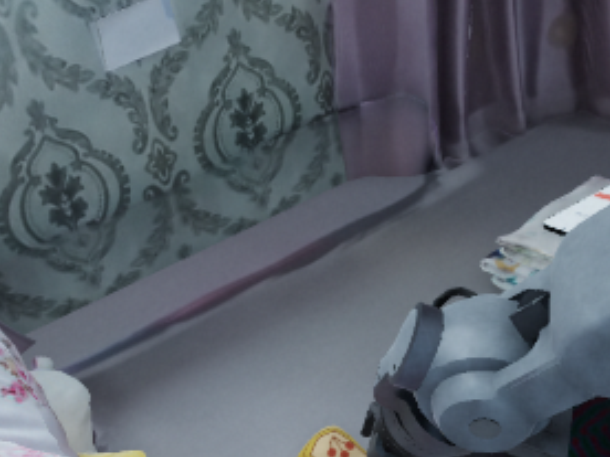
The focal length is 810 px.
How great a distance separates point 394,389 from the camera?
55.8 centimetres

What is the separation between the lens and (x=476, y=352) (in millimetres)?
491

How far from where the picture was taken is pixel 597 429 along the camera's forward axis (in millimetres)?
741

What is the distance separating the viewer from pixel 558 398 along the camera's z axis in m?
0.472

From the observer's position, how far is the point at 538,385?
469 mm

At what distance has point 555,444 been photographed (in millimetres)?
574

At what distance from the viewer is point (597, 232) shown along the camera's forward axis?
18.61 inches

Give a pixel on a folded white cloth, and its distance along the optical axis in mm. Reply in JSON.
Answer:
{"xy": [549, 241], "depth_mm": 1158}
